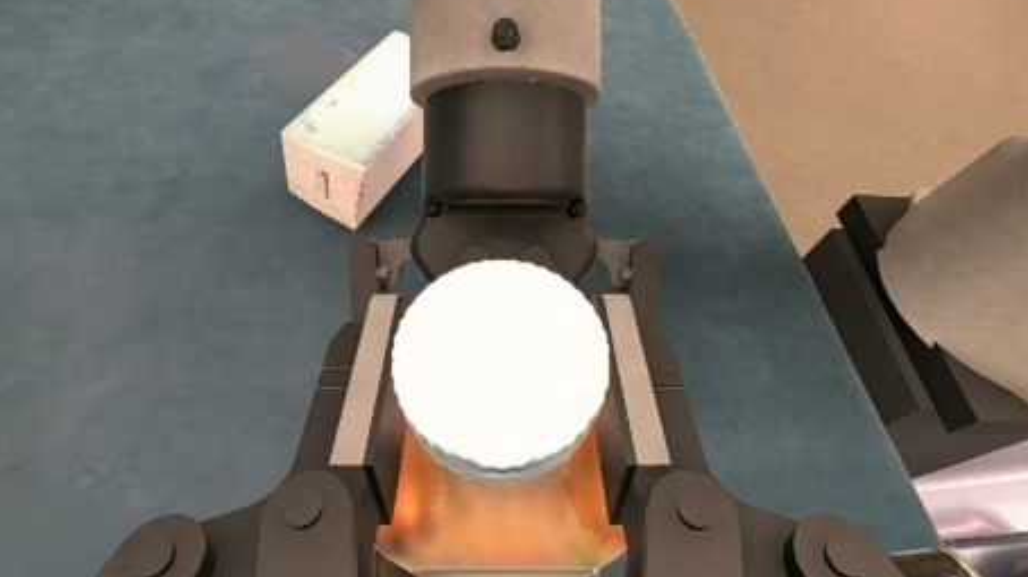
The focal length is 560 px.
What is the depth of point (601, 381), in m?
0.095
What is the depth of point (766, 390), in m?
0.334
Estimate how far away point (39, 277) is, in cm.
31.6
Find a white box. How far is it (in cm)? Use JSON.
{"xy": [333, 139], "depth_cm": 33.9}
